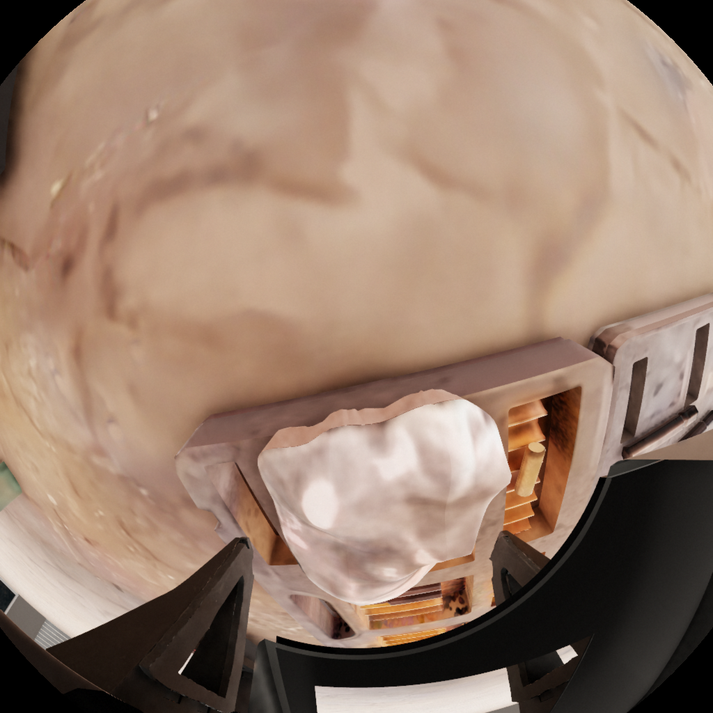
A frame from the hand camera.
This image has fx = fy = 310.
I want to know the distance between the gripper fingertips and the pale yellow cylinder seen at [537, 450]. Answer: around 77 mm
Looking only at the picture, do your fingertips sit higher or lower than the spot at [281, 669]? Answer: higher
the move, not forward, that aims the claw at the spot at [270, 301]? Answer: left by 40 mm / up by 80 mm
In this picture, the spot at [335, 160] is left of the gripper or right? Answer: left
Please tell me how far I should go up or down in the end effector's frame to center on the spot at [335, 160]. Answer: up by 134 mm
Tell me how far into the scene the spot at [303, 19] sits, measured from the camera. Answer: around 73 mm
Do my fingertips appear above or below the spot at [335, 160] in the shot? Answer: below
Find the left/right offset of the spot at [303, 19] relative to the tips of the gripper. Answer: left by 29 mm
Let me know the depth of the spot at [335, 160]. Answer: around 98 mm
